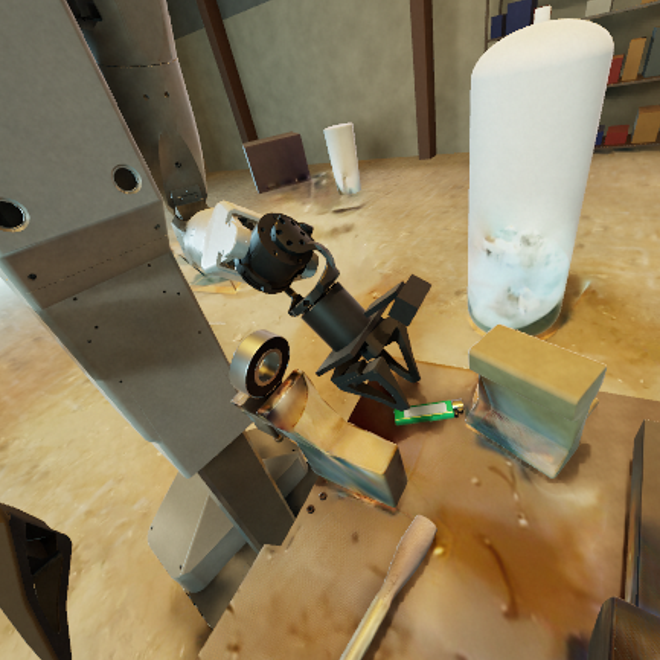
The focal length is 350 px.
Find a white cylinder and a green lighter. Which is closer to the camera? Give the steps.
White cylinder: pixel (534, 145), depth ≈ 129.5 cm
Green lighter: pixel (442, 412), depth ≈ 40.5 cm
Comparison: 40.5 < 129.5
Closer: green lighter
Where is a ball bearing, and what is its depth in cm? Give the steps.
Location: (255, 380)
Edges: (244, 392), (274, 333)
Size in pixels = sqrt((274 - 244)^2 + (392 - 333)^2) = 66 px
Real size ≈ 6.0 cm
Depth = focal length * real size / size in pixels = 350 * 6.0 / 66 = 31.8 cm
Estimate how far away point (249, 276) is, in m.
0.362
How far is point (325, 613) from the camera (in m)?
0.301
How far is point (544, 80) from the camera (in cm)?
117.6
